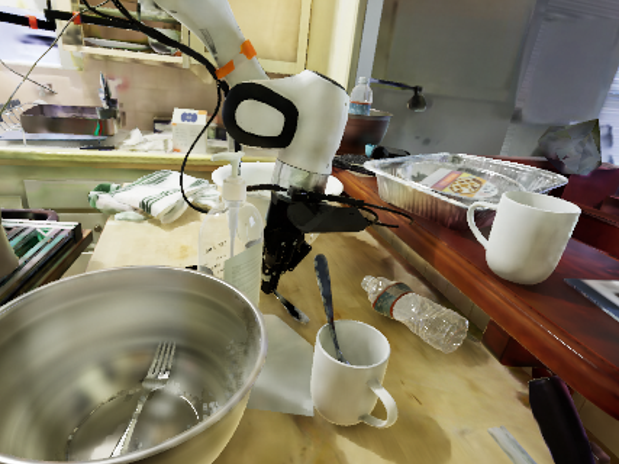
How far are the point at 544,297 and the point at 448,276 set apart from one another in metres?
0.122

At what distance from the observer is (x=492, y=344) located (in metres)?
0.488

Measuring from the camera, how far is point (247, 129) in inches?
21.29

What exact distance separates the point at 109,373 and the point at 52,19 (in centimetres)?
106.9

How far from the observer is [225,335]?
17.77 inches

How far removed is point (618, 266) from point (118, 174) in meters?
1.536

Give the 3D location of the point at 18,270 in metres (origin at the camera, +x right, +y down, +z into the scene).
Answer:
(-0.551, 0.073, 0.721)

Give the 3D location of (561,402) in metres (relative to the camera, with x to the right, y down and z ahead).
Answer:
(0.244, 0.165, 0.372)

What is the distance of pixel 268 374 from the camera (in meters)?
0.502

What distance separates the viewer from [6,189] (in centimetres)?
140.3

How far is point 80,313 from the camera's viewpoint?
428mm

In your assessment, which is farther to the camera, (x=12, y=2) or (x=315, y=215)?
(x=12, y=2)

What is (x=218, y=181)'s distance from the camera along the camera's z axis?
722 mm

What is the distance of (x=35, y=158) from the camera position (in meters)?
1.353

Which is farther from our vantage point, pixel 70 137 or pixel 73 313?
pixel 70 137

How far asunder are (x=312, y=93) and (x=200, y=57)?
0.204 meters

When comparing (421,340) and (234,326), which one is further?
(421,340)
